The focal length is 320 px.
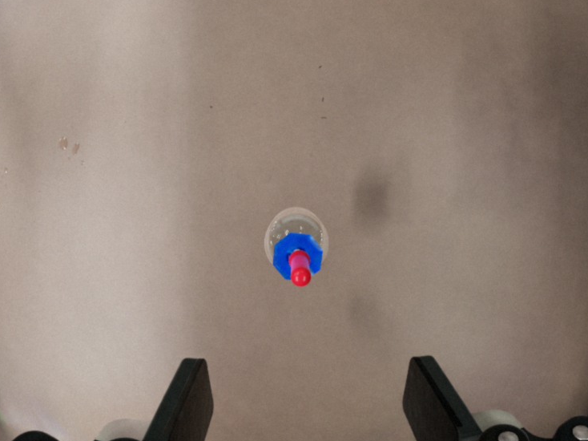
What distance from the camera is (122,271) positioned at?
13.52 inches

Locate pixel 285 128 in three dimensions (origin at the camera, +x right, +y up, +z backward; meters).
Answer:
(-0.009, 0.095, -0.322)

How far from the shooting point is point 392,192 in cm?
33.2

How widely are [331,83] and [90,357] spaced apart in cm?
47.3

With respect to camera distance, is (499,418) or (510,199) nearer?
(499,418)

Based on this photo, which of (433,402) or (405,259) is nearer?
(433,402)

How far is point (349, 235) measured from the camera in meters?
0.338

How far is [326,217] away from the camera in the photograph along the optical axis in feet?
1.100

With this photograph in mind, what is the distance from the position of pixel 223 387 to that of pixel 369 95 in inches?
15.36

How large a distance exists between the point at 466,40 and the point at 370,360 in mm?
409

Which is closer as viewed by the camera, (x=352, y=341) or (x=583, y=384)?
(x=352, y=341)

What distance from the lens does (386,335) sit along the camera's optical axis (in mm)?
356

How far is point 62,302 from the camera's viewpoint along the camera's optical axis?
35.0cm

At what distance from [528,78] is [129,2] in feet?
1.690

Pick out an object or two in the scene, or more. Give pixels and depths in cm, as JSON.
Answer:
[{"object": "red rounded rod", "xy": [296, 259], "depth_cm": 21.7}, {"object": "clear bottle", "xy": [278, 244], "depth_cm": 23.3}]

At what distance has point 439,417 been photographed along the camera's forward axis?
63 millimetres

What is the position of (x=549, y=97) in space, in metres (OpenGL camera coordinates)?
(0.344, 0.166, -0.313)

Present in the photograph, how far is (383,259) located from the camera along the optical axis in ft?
1.123
